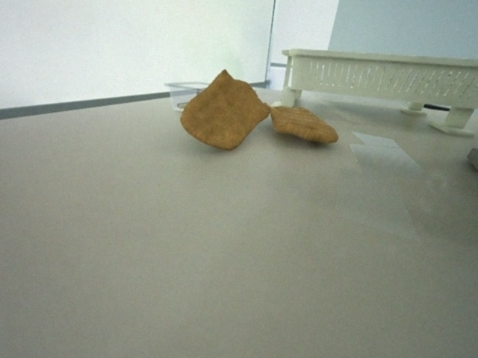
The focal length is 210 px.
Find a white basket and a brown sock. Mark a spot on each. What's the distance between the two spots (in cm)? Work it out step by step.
White basket: at (445, 75), depth ≈ 32.6 cm
Brown sock: at (236, 105), depth ≈ 26.4 cm
Gap across the image ≈ 32.9 cm
Depth gap = 32.6 − 26.4 = 6.2 cm
Distance = √(gap across the image² + depth gap²) = √(32.9² + 6.2²) = 33.5 cm
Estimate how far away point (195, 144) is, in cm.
22.3
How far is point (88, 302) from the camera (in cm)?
7.5
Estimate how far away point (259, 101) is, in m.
0.289
